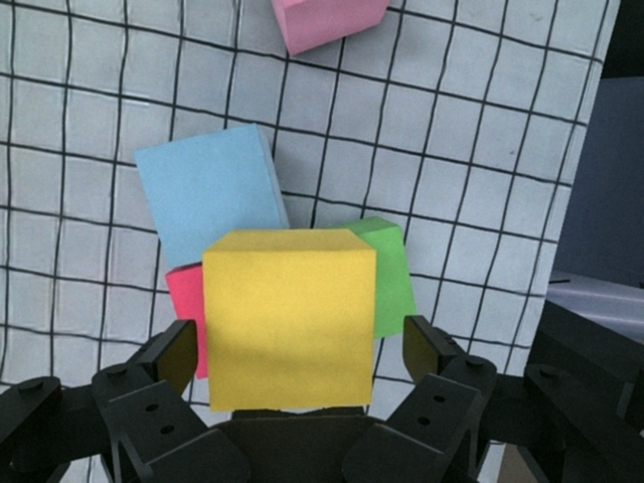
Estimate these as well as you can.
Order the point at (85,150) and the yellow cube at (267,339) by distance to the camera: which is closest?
The yellow cube at (267,339) is closest.
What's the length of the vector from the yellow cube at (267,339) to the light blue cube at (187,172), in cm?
They're about 11 cm apart.
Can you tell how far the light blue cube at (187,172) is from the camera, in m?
It's 0.20 m away.
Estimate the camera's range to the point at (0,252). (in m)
It's about 0.27 m away.
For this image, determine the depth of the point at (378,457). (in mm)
I'd estimate 56 mm.
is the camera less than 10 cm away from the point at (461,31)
No.
